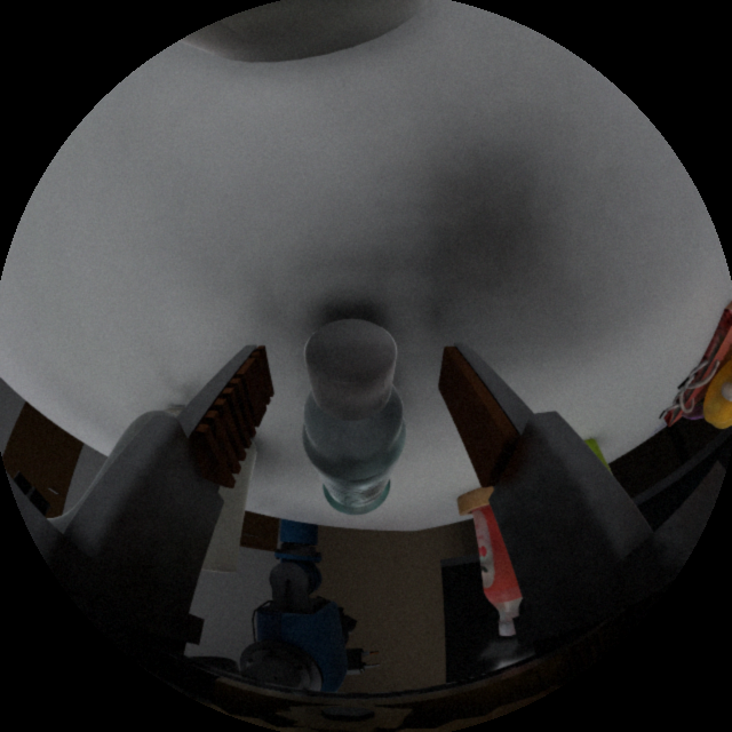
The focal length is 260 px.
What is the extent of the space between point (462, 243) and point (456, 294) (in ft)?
0.06

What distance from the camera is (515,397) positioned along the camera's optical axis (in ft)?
0.15

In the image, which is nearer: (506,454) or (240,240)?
(506,454)

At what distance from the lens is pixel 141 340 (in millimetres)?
90

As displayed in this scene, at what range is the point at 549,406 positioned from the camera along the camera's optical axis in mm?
142

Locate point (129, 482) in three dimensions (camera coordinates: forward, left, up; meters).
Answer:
(0.021, 0.031, -0.015)

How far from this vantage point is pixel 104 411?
14.3 centimetres

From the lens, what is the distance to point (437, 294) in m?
0.08

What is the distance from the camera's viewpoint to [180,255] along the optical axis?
6.4 centimetres

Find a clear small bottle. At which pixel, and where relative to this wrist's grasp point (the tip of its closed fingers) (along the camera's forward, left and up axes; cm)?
(353, 450), offset (0.7, 0.1, -2.7)

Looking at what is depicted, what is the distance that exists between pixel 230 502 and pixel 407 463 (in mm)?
135

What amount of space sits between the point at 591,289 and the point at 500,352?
2.03 inches

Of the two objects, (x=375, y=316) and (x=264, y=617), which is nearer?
(x=375, y=316)

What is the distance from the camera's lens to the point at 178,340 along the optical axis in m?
0.09

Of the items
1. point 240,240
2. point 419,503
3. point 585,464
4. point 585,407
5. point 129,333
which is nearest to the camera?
point 585,464

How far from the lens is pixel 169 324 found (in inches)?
3.34

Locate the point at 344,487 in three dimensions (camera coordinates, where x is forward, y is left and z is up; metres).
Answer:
(0.104, 0.009, -0.053)

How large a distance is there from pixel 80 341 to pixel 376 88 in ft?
0.61
